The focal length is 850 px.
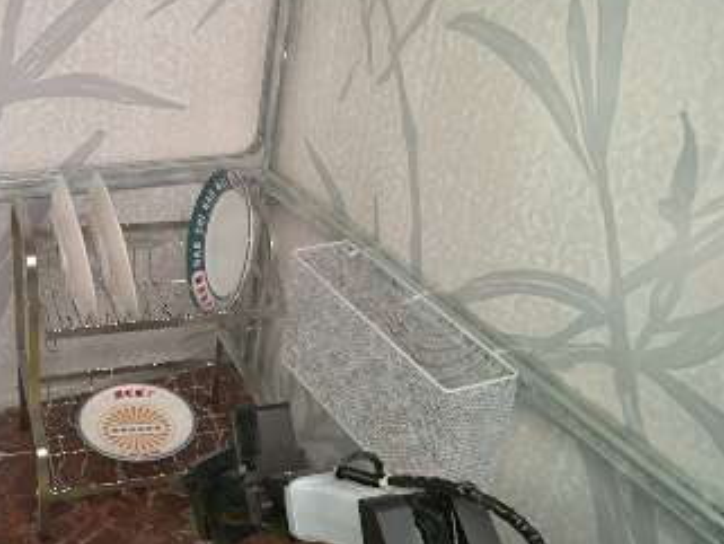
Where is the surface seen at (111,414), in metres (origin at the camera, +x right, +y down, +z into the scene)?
(-0.372, 0.213, 1.223)

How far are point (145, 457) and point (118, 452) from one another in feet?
0.133

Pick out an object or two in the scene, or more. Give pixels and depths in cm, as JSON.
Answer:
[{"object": "mesh basket", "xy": [368, 448], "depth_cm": 105.8}, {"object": "white plate", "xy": [213, 226], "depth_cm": 117.6}]

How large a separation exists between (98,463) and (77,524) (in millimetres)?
123

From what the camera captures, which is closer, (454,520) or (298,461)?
(454,520)

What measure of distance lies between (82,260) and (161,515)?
0.414 meters

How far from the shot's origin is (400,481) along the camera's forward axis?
2.192 feet

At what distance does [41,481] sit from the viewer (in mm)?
1025

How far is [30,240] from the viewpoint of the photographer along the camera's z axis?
959mm

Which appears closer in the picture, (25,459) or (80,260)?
(80,260)

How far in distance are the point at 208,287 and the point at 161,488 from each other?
305 mm

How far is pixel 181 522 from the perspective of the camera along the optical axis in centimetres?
115.2

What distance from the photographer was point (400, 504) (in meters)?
0.628

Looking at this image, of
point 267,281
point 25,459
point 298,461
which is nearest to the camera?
point 298,461

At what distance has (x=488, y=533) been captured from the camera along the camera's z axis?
2.108 feet

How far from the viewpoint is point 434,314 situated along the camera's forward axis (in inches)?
41.75

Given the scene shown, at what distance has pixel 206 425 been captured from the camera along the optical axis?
4.404 feet

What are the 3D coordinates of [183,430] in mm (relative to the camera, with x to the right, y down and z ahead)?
(-261, 233, 1218)
